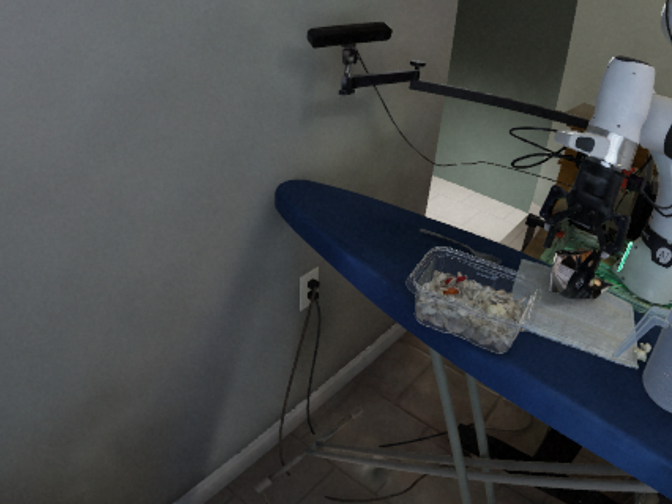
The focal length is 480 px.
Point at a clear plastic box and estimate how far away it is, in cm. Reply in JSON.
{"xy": [475, 323], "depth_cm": 64.0}
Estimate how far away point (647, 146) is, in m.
0.657
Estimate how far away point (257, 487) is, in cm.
139.4
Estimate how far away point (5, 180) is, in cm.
56.8
